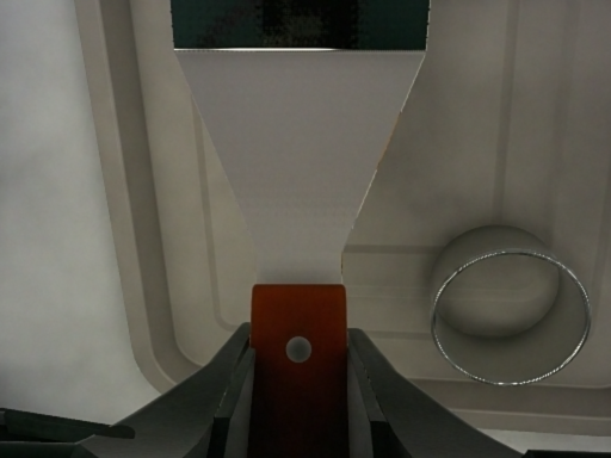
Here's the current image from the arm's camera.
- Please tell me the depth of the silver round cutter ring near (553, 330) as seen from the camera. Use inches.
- 9.1 inches.
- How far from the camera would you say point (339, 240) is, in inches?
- Maybe 5.3 inches.
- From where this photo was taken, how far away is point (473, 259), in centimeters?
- 20.3 centimeters.
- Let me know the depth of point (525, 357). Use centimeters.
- 23.0 centimeters, roughly.
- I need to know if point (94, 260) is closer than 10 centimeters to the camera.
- No
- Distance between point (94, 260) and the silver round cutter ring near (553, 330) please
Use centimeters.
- That's roughly 21.8 centimeters.
